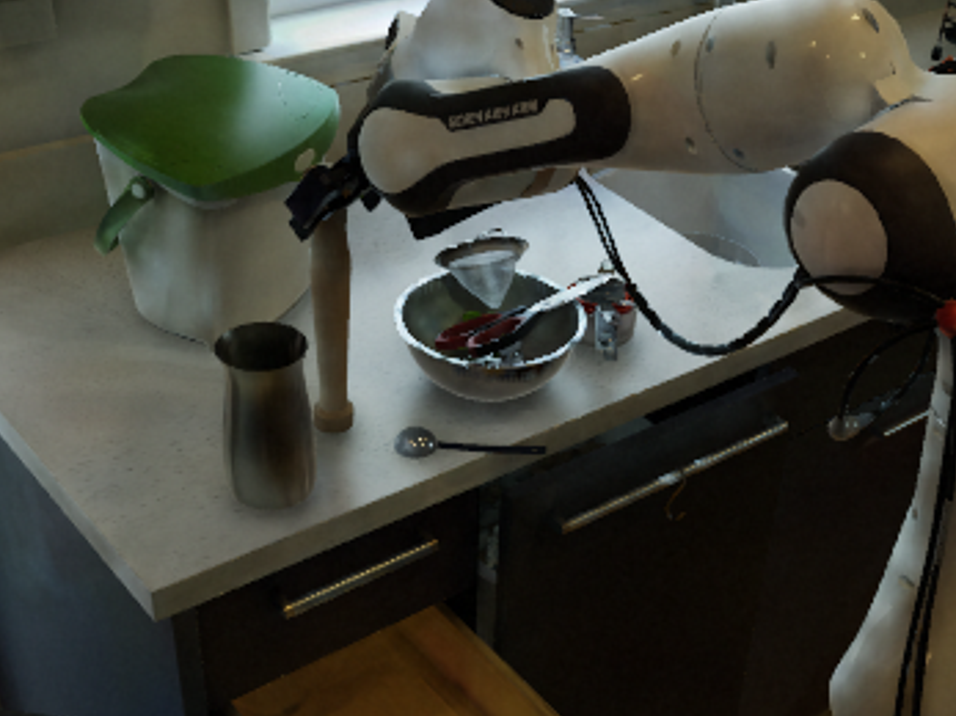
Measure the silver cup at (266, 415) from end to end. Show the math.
Physical span ≈ 17.2 cm
Edge pixels: (260, 322), (273, 508)
Apparent span = sqrt((273 - 260)^2 + (508 - 322)^2) = 186 px
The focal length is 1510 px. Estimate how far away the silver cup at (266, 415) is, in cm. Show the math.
Distance from the camera = focal length * physical span / apparent span = 1510 * 17.2 / 186 = 139.6 cm
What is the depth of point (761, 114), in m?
0.934
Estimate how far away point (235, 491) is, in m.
1.402
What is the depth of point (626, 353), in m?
1.689
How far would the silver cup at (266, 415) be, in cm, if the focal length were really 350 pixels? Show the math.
Distance from the camera = focal length * physical span / apparent span = 350 * 17.2 / 186 = 32.4 cm
